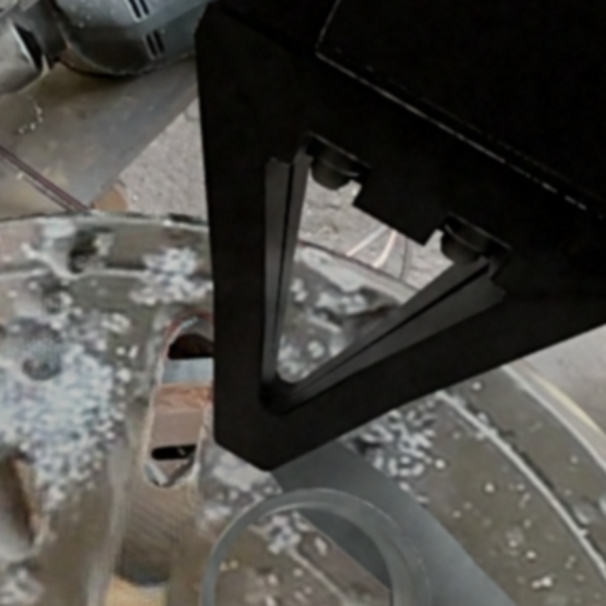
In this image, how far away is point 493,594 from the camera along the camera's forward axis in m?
0.16

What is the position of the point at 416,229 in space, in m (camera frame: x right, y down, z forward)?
(0.015, -0.009, 0.111)

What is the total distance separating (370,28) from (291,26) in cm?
3.1

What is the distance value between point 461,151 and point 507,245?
0.01m

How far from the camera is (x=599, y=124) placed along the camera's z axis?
7.3 centimetres

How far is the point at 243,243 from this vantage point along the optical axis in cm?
12.4

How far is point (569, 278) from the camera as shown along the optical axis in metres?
0.11

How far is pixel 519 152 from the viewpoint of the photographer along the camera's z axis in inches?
2.96

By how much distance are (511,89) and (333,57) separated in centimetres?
1.6

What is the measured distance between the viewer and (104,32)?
20.45 inches

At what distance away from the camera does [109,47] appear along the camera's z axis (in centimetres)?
52.5

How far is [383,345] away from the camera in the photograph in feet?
0.44

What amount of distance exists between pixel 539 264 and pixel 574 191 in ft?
0.11

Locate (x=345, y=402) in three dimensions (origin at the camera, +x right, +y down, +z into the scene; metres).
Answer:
(0.007, 0.018, 0.137)

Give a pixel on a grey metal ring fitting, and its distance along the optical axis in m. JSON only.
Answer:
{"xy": [365, 518], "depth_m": 0.137}
